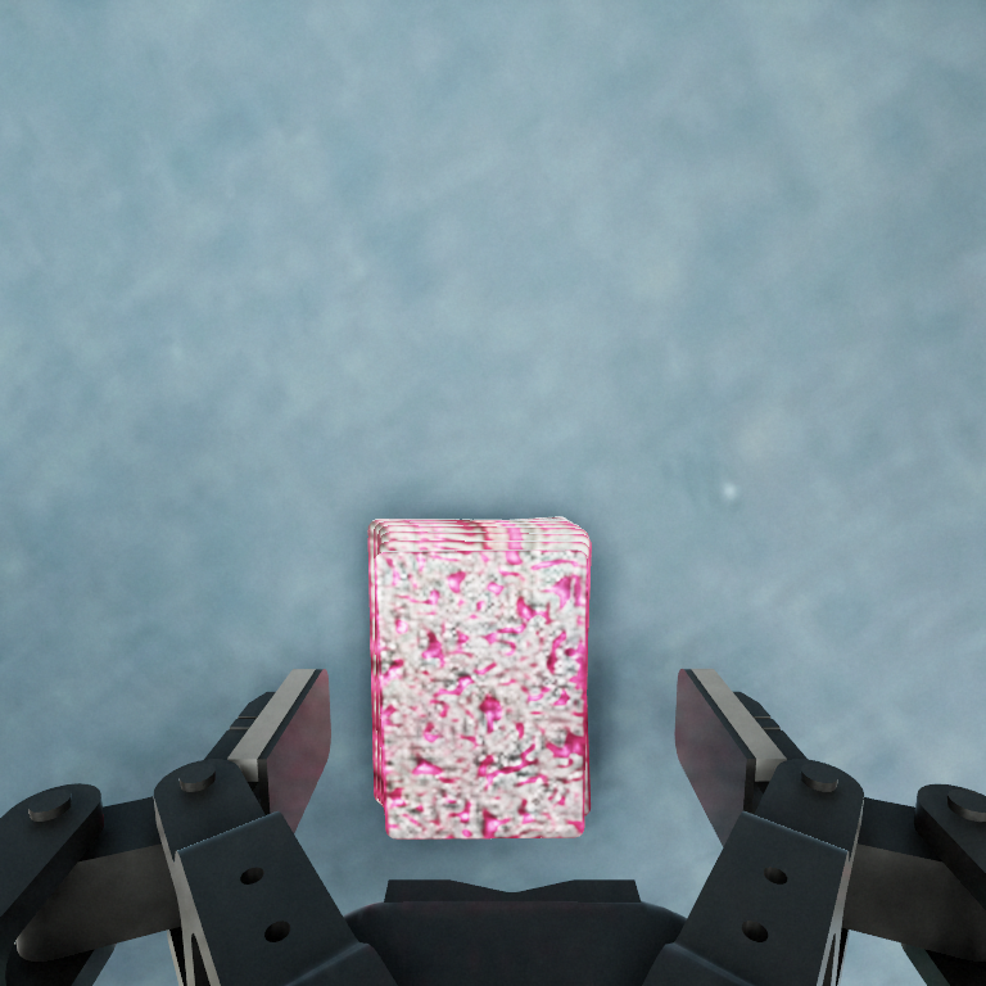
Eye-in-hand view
Wrist camera up/down from the tool axis toward pixel [663, 274] ... up
fingers-to-pixel [147, 511] vertical offset, gripper frame ... 3.6 cm up
EE-frame vertical error pixel [797, 148] ... 13.6 cm up
camera range to pixel [797, 148] ... 16.5 cm
sideways offset of pixel [147, 511] from fingertips ... 10.5 cm to the left
